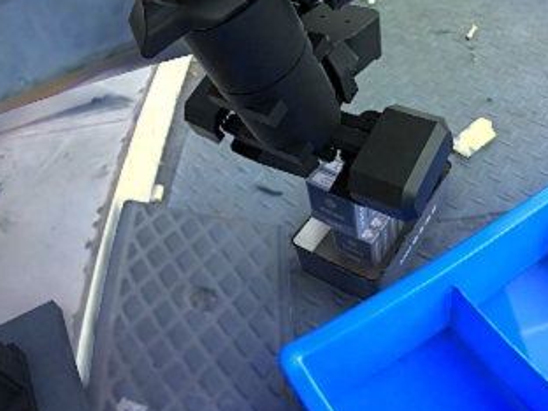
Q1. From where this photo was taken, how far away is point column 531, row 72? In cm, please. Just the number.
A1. 63.6

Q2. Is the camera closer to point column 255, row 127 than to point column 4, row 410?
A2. yes

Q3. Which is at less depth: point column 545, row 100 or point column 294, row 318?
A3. point column 294, row 318

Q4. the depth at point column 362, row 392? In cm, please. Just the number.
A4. 39.6

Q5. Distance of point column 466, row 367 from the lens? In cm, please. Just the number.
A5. 38.5

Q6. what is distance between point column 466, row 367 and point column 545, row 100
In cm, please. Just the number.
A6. 41.6

